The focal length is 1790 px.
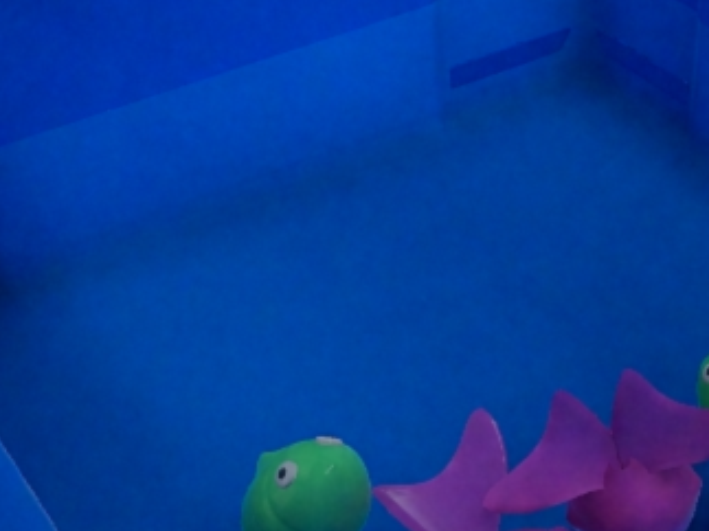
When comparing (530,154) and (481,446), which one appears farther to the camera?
(530,154)

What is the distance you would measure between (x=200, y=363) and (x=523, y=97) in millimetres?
105

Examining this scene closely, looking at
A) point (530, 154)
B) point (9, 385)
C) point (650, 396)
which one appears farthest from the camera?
point (530, 154)

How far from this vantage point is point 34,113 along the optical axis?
32.3 centimetres

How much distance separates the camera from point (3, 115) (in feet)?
1.049

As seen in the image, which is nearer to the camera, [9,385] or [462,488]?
[462,488]

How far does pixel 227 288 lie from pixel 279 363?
26 mm

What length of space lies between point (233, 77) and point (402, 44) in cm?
3.8

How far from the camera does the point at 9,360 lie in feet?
1.045

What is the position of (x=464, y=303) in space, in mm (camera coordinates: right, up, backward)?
(20, -7, -323)

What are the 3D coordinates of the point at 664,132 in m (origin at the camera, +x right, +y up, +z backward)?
(0.063, 0.027, -0.365)

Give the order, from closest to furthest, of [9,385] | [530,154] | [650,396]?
[650,396], [9,385], [530,154]

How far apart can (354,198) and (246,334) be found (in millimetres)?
47

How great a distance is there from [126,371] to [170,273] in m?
0.030

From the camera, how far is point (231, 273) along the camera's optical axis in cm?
33.6

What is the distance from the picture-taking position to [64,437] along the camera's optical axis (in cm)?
30.0

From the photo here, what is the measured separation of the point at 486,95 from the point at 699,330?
8.6cm

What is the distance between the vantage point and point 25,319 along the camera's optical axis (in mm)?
329

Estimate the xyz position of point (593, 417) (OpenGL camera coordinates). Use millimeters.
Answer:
(30, -19, -222)

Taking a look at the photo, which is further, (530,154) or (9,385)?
(530,154)

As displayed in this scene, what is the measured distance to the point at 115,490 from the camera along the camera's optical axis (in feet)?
0.946

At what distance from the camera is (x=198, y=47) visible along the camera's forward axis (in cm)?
33.4

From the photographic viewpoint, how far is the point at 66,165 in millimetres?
331
